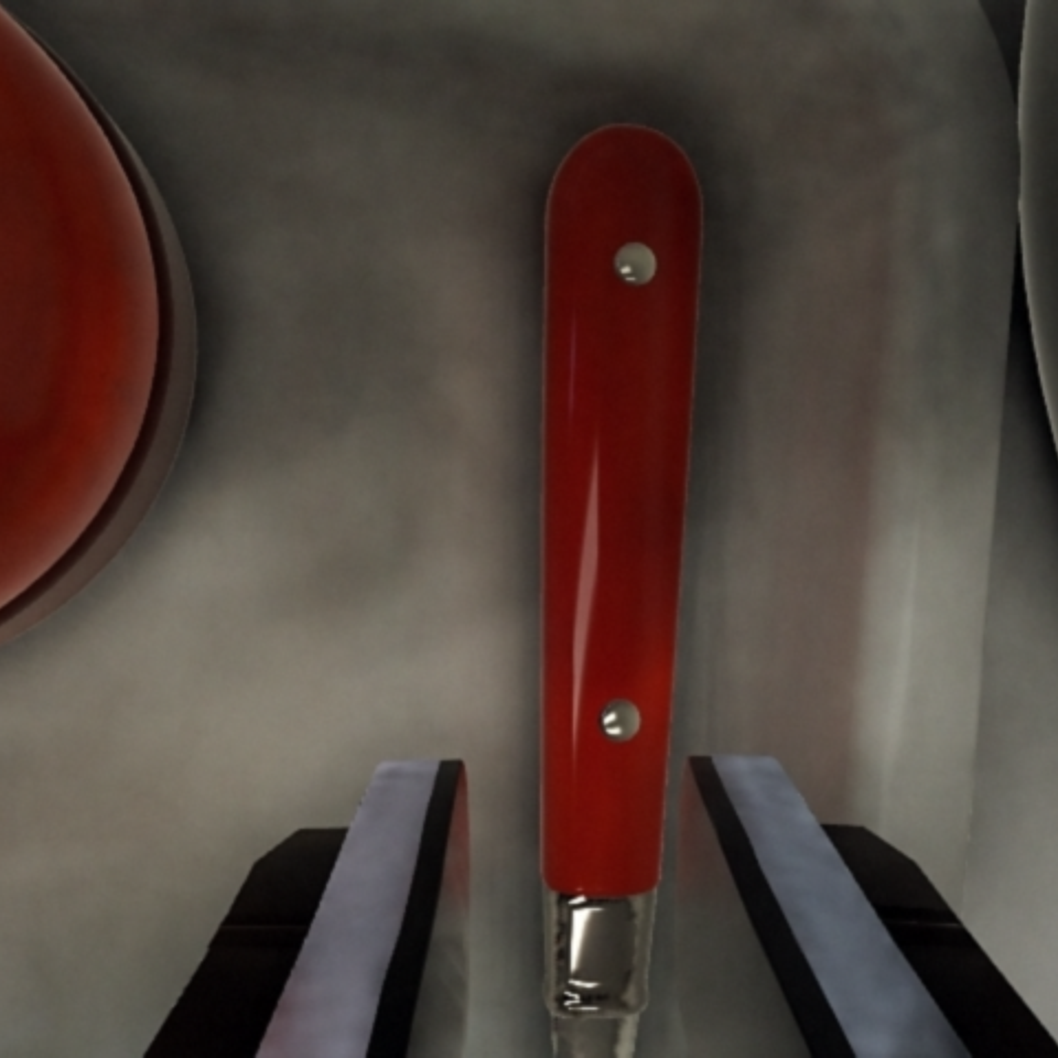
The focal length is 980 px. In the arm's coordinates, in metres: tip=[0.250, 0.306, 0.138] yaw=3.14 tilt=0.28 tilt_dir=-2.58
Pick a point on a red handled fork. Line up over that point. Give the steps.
Red handled fork: at (611, 490)
Spot straight below the gripper: (480, 768)
Offset right in the picture ≈ 0.012 m
Offset up in the picture ≈ 0.033 m
Picture right, in the arm's axes = (cos(yaw), sin(yaw)) = (cos(3.14), sin(3.14)) = (-1.000, 0.002)
Picture up, in the arm's axes = (-sin(yaw), cos(yaw)) = (-0.002, -1.000)
Move = offset right · picture right + offset up · picture up = 0.012 · (-1.000, 0.002) + 0.033 · (-0.002, -1.000) = (-0.012, -0.033) m
New position = tip + move = (0.250, 0.306) + (-0.012, -0.033) = (0.238, 0.273) m
Length of the move = √((-0.012)² + (-0.033)²) = 0.035 m
Lined up before moving (within 0.02 m)? 0.035 ≥ 0.02, so no
